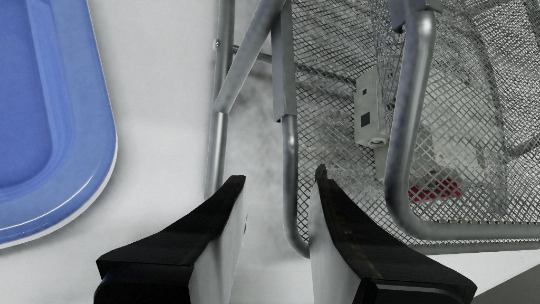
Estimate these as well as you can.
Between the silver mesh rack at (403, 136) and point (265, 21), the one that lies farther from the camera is point (265, 21).
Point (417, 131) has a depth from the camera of three inches.
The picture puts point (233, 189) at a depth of four inches.
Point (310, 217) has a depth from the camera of five inches.
